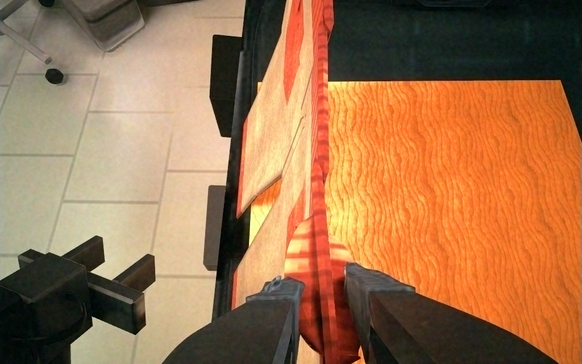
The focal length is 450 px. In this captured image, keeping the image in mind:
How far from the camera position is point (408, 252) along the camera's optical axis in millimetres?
422

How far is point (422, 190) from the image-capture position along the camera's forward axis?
452 millimetres

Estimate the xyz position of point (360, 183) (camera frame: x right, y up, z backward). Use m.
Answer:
(0.071, -0.002, -0.456)

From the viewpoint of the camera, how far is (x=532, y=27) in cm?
67.5

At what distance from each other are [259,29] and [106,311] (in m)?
0.511

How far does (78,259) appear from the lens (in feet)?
1.044

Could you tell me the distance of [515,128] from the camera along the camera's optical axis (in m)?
0.483

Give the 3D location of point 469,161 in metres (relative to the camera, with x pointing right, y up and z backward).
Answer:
(0.187, 0.022, -0.466)

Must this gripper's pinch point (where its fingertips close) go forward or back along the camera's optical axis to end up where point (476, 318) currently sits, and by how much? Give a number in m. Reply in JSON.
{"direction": "back", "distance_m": 0.052}

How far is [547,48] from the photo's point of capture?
2.149 feet

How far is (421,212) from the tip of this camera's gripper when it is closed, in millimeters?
317

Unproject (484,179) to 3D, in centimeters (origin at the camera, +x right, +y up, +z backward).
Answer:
(19.8, 0.3, -45.6)

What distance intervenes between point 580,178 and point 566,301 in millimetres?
133

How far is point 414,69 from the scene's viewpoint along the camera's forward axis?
64.3cm

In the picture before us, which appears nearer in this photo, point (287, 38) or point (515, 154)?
point (287, 38)

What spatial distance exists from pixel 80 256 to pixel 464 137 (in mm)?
387

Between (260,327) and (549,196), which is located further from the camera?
(549,196)

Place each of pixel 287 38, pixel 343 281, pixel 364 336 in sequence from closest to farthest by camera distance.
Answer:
pixel 364 336 < pixel 343 281 < pixel 287 38

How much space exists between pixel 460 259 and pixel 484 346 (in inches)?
14.30

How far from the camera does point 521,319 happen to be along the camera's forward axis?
0.392 m

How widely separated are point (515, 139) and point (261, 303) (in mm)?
447

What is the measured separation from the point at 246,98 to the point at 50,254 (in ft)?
1.283

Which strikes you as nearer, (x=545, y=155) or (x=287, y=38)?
(x=287, y=38)

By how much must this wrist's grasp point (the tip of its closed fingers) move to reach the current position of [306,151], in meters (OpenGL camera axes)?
(-0.003, 0.046, -0.089)

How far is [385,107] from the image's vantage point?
500mm

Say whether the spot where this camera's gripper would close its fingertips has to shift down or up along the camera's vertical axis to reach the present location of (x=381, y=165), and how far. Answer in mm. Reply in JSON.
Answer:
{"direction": "up", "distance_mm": 47}

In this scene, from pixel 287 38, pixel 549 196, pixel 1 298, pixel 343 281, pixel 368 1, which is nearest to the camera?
pixel 343 281
